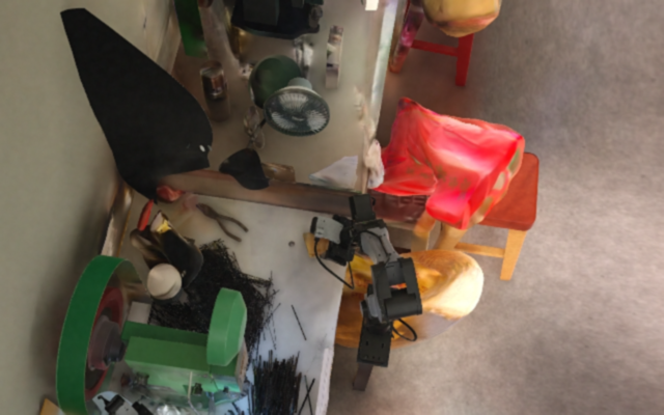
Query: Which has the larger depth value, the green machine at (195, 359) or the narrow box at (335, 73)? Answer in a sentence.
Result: The narrow box is deeper.
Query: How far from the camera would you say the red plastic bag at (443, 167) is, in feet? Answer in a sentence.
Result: The camera is 8.1 ft from the red plastic bag at (443, 167).
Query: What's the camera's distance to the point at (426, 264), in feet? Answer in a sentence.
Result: The point at (426, 264) sits about 8.5 ft away.
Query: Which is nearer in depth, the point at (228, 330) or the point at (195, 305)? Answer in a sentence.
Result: Pretty sure it's the point at (228, 330).
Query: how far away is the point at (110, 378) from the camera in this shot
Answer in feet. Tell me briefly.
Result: 7.0 ft or so.
